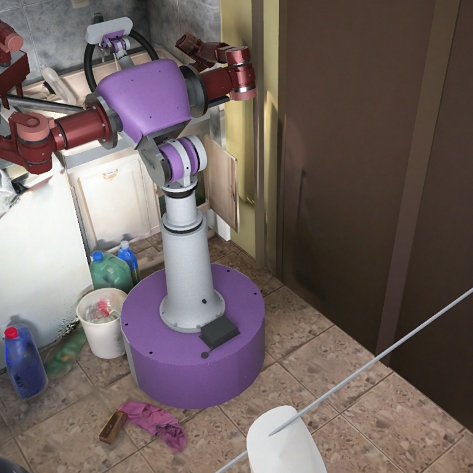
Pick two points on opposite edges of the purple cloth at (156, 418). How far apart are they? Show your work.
Actual size ≈ 10.3 cm
Opposite edges: (148, 431), (163, 409)
Apparent size = √((163 − 148)² + (431 − 409)²) = 27 px
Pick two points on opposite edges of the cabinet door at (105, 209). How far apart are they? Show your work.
Actual size ≈ 31.7 cm
Opposite edges: (80, 216), (146, 200)
Apparent size = √((146 − 80)² + (216 − 200)²) = 68 px
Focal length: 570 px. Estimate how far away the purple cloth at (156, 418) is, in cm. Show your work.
Depth = focal length × actual size / apparent size = 570 × 10.3 / 27 = 217.4 cm
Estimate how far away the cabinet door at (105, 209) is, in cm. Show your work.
Depth = focal length × actual size / apparent size = 570 × 31.7 / 68 = 265.7 cm
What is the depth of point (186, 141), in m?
1.79
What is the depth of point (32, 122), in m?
1.59
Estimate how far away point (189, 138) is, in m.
1.81
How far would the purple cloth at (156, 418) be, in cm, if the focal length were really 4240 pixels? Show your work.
Depth = focal length × actual size / apparent size = 4240 × 10.3 / 27 = 1617.5 cm
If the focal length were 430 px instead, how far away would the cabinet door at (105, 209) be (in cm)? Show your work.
Depth = focal length × actual size / apparent size = 430 × 31.7 / 68 = 200.5 cm
